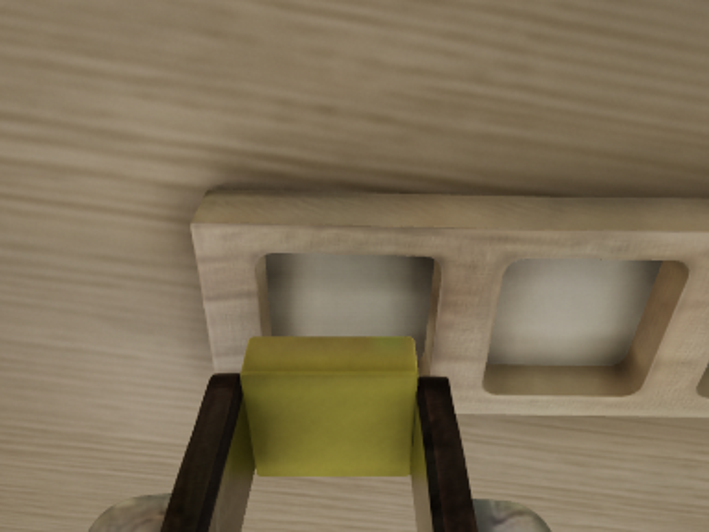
The yellow block at column 324, row 392 is how far from the spot at pixel column 19, row 479?
Best guess: 13.6 centimetres.
the camera and the spot at pixel column 434, row 174 more than 20 centimetres apart? Return a boolean.
False
Guess how far the yellow block at column 324, row 392 is from the lens.
That's 10.6 centimetres.
Depth comparison between the spot at pixel column 554, row 514 and the spot at pixel column 216, row 290: which is farther?
The spot at pixel column 554, row 514, by depth.
Of the spot at pixel column 331, row 12 and the spot at pixel column 111, row 399, which one is farther from the camera?
The more distant is the spot at pixel column 111, row 399.
